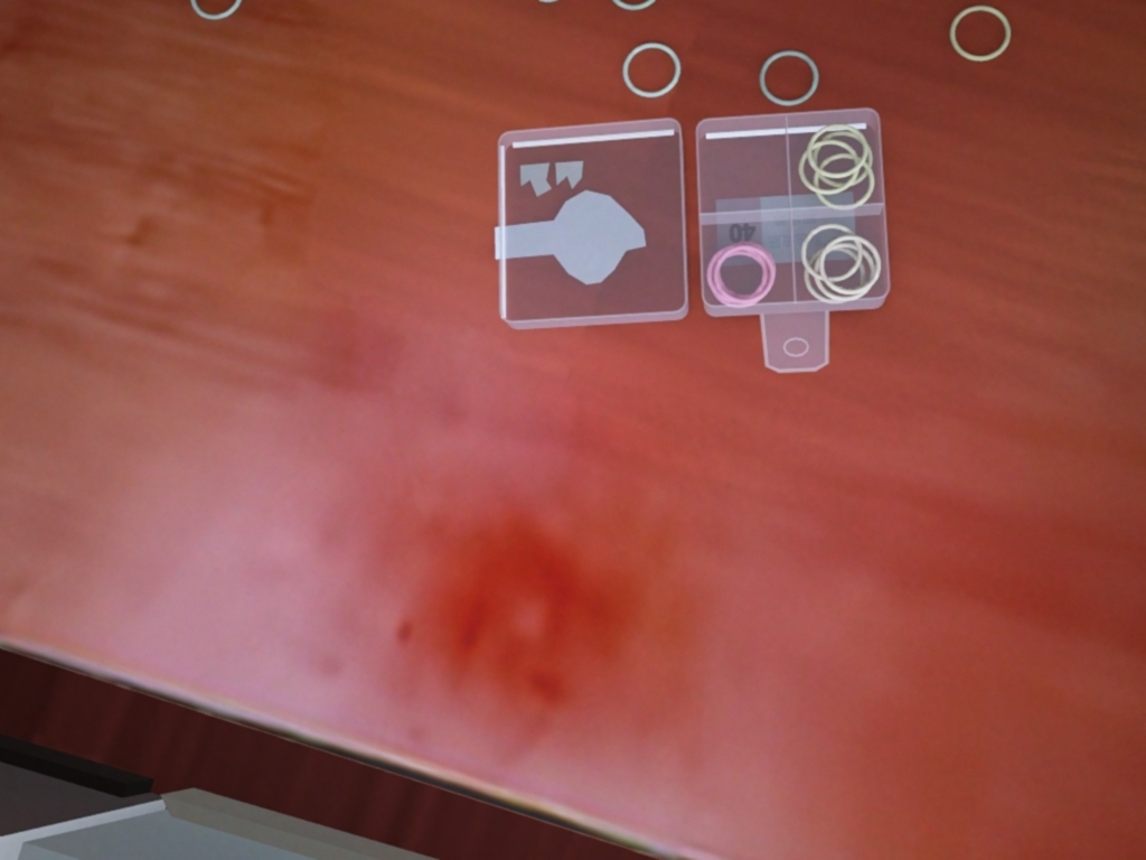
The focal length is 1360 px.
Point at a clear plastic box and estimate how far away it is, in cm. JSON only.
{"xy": [600, 250], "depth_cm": 47.3}
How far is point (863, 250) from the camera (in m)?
0.46
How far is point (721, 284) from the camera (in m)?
0.46
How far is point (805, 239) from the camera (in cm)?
45.9
